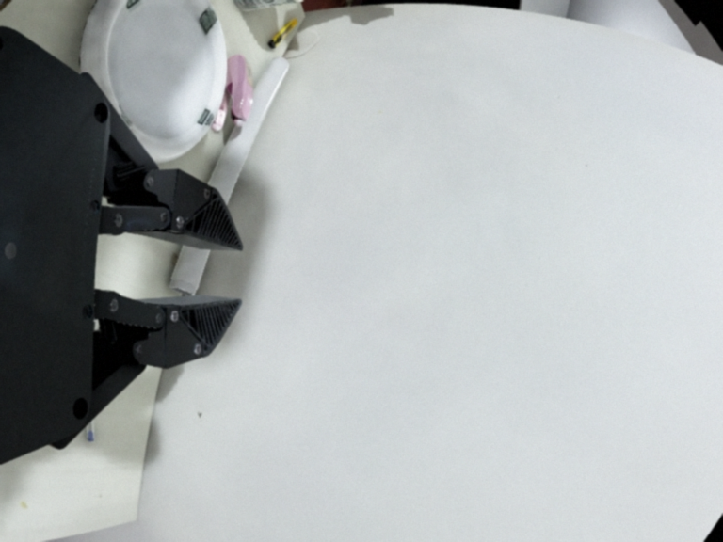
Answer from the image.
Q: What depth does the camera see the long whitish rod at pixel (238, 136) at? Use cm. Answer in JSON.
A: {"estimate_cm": 46.4}
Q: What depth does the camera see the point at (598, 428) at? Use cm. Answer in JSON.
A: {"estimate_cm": 28.9}
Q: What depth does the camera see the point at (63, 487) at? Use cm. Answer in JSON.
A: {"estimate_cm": 23.0}
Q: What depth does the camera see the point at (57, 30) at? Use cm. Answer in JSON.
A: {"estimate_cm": 18.2}
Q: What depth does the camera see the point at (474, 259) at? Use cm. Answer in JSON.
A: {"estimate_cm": 38.7}
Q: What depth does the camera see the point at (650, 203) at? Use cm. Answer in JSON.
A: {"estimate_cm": 35.9}
